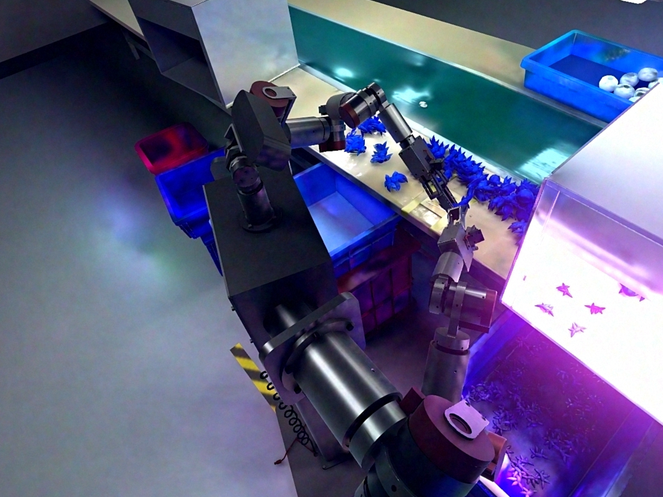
For point column 476, row 484 versus point column 459, row 358, closer to the camera is point column 459, row 358.
In the real scene, point column 312, row 286 and point column 451, row 355 are separated by 0.283 metres, point to point.
The camera sees point column 312, row 286 at a depth of 0.649 metres.
Looking through the camera, point column 579, row 58 is about 1.616 metres away.
The 3D distance between point column 476, row 484 and point column 579, row 58 comes to 1.579 metres.
The 3D distance between point column 459, row 358 and point column 628, row 354 comes to 0.440 metres.
The camera is separated from point column 628, row 354 by 0.885 metres.
